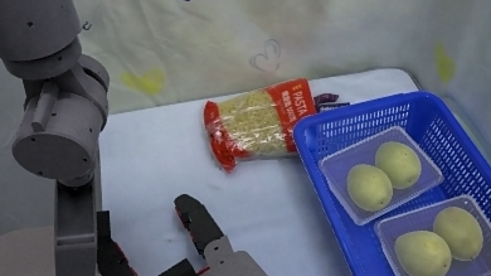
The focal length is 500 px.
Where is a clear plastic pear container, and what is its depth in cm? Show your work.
Pixel: (348, 175)
Edge pixels: (335, 195), (422, 150)
Span in the image = √((422 − 335)² + (195 − 150)²) = 98 px
True span ≈ 16.3 cm
Distance from the camera = focal length × true span ÷ span in the image = 500 × 16.3 ÷ 98 = 83.2 cm
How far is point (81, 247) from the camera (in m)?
0.557
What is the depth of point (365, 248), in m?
0.784
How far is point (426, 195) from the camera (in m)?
0.850
